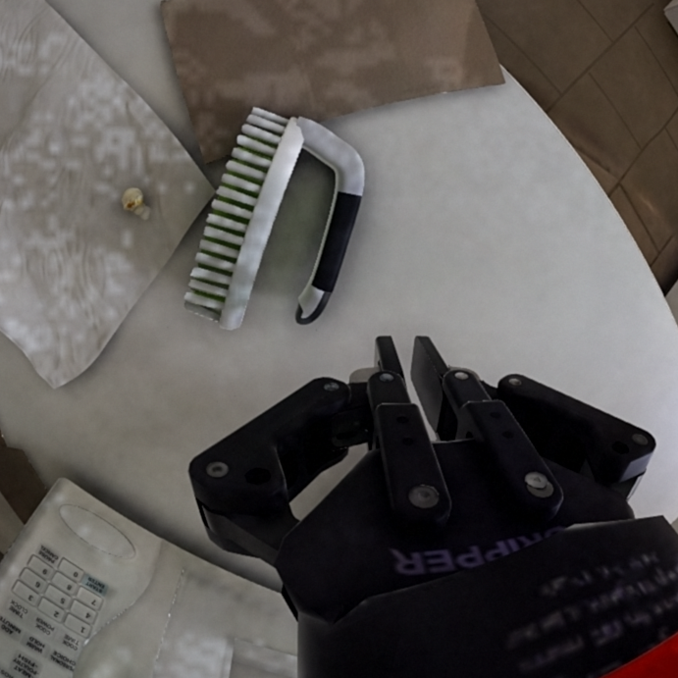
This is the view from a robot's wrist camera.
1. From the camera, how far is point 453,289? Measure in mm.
Looks like 199 mm.
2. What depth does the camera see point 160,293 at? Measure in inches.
Estimated at 7.8 in.
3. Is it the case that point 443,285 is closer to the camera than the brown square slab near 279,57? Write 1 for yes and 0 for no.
0
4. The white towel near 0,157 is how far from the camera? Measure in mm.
The white towel near 0,157 sits about 154 mm away.
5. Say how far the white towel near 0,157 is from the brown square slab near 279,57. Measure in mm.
My estimate is 194 mm.
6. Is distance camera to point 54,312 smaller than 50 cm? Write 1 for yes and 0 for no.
1
